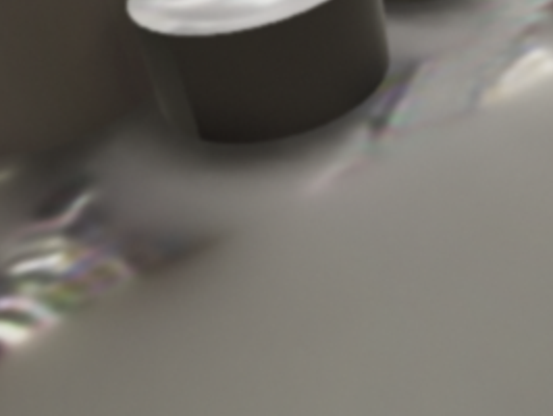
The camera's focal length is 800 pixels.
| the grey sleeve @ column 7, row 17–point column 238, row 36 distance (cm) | 4.5 |
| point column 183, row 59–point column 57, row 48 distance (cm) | 2.8 |
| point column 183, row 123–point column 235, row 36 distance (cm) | 2.5 |
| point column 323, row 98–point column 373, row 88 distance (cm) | 1.3 |
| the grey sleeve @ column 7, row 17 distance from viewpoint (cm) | 14.3 |
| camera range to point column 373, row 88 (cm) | 15.1 |
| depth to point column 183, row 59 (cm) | 13.9 |
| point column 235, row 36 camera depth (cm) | 13.3 |
